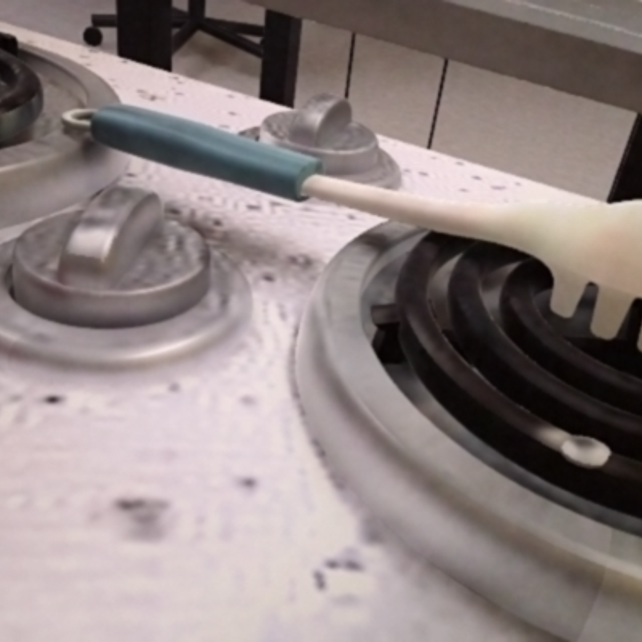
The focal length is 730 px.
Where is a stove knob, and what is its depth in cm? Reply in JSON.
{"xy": [101, 265], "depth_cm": 12.7}
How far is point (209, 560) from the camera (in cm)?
10.1
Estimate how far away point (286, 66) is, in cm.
90.4
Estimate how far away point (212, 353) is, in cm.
13.7
